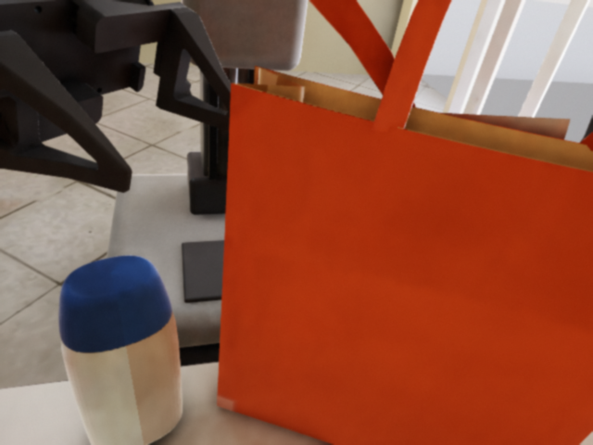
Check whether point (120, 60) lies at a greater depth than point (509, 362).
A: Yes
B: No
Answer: A
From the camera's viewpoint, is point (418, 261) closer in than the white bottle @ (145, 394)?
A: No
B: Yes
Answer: B
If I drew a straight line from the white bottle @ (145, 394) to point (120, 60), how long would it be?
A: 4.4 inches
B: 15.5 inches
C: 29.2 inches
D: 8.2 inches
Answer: D
